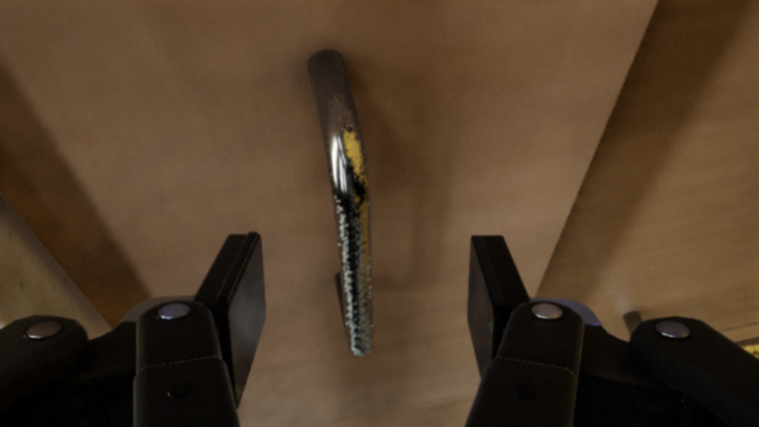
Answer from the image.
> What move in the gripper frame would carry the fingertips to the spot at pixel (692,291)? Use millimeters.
In the gripper frame, the offset from the fingertips to the spot at pixel (692,291) is 151 millimeters right, 83 millimeters down and 162 millimeters forward.
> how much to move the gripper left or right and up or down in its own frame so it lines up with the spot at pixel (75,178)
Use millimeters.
It's 69 millimeters left and 18 millimeters up in the gripper's frame.
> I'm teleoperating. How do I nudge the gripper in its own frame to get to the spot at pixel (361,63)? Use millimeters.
In the end effector's frame, the offset from the fingertips to the spot at pixel (361,63) is 1 millimeter left, 46 millimeters up and 9 millimeters forward.
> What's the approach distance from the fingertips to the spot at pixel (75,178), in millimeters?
That'd be 13 millimeters.
